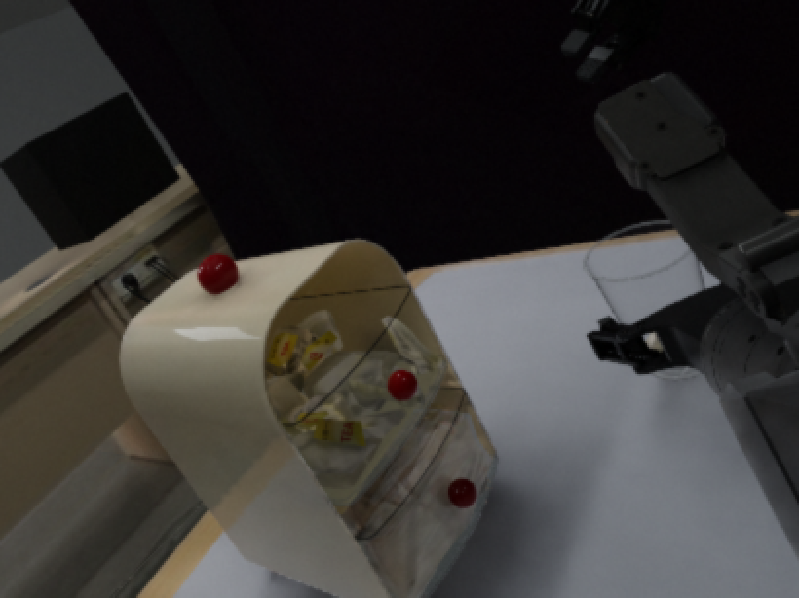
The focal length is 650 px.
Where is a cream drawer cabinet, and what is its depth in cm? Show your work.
Pixel: (213, 388)
Edge pixels: (208, 255), (442, 579)
Size in pixels = sqrt((442 - 208)^2 + (579 - 255)^2) = 400 px
True size: about 22.7 cm
Distance from the camera = focal length * true size / size in pixels = 650 * 22.7 / 400 = 36.9 cm
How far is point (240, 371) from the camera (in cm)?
32.7
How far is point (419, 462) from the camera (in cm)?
39.5
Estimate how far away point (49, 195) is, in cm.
205.2
